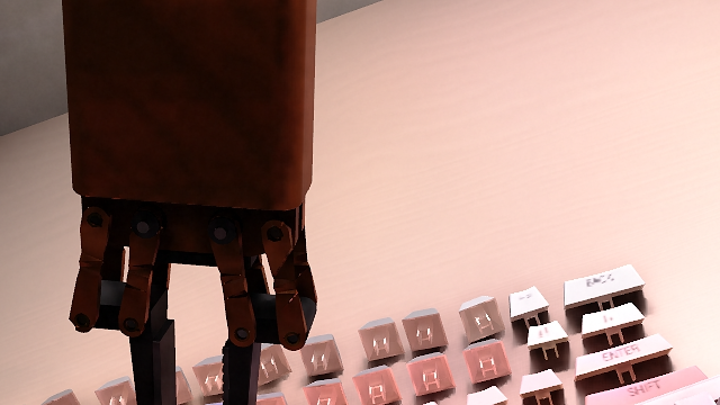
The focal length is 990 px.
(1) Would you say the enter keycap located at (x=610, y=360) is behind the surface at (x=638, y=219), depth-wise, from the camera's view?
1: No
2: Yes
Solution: 1: No
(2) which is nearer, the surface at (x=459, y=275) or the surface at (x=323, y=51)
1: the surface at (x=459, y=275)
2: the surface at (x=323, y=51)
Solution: 1: the surface at (x=459, y=275)
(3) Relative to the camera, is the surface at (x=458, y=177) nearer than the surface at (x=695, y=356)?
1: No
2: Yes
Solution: 1: No
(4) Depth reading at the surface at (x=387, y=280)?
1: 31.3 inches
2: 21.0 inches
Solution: 2: 21.0 inches
